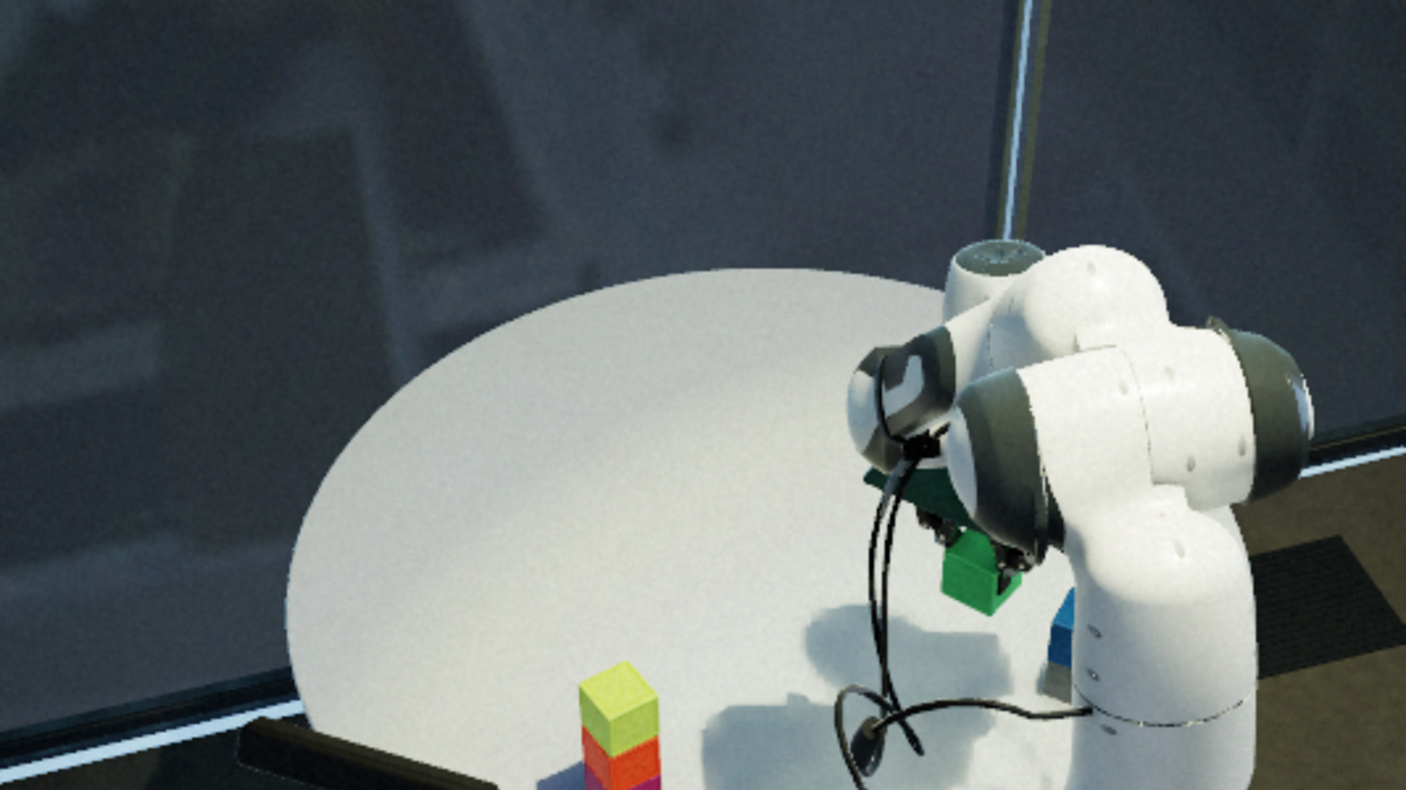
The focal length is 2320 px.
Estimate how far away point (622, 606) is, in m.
2.367
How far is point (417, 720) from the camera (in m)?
2.278
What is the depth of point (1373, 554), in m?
3.354
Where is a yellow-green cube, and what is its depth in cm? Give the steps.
Location: (627, 722)
Endpoints: (601, 671), (638, 745)
Apparent span = √((638 − 601)² + (745 − 671)²) = 83 px
True span ≈ 7.4 cm
Depth = focal length × true span ÷ apparent span = 2320 × 7.4 ÷ 83 = 206.8 cm
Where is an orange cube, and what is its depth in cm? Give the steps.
Location: (612, 775)
Endpoints: (584, 759), (660, 759)
Apparent span = 660 − 584 = 76 px
True span ≈ 7.1 cm
Depth = focal length × true span ÷ apparent span = 2320 × 7.1 ÷ 76 = 216.7 cm
